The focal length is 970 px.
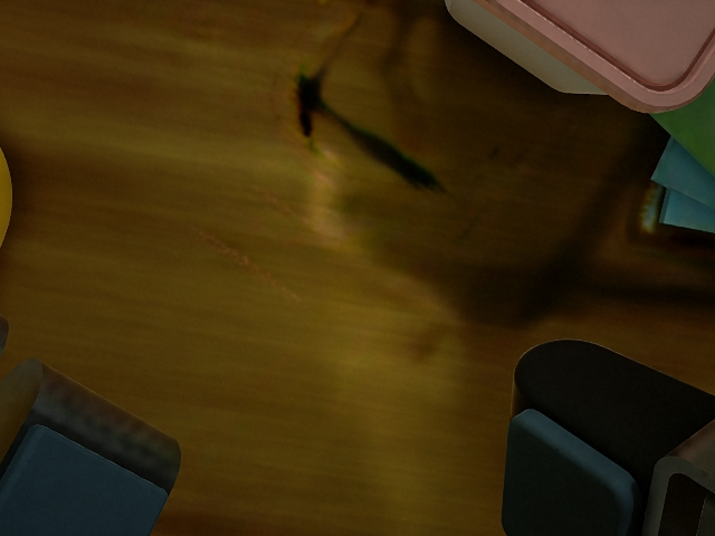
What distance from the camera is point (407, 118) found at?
304 millimetres

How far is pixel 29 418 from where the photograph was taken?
0.123 meters

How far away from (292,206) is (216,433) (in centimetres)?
7.5

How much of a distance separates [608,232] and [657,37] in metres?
0.089

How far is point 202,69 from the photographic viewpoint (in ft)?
0.978

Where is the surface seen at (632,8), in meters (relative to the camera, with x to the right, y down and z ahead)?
(0.066, -0.062, 0.233)

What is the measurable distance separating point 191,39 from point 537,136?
0.112 metres

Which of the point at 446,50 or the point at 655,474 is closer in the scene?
the point at 655,474

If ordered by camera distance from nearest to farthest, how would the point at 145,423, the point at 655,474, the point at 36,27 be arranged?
the point at 655,474 → the point at 145,423 → the point at 36,27

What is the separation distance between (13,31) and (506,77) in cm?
15.1

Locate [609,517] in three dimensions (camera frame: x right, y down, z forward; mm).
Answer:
(28, 28, 110)

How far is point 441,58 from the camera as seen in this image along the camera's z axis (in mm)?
304

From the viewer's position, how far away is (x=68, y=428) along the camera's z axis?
0.416 feet

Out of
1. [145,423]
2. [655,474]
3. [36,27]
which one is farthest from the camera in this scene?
[36,27]

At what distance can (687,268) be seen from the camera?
31.4cm

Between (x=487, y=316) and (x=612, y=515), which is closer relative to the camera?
(x=612, y=515)

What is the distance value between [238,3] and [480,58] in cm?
7.7

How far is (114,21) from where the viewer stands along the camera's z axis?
0.295 m

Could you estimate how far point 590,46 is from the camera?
0.236m

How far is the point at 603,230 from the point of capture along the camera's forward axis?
31.1 cm

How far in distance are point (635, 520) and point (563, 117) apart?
0.214 meters

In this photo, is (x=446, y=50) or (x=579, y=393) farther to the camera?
(x=446, y=50)

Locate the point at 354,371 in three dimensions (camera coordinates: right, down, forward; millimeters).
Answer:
(-1, 33, 308)
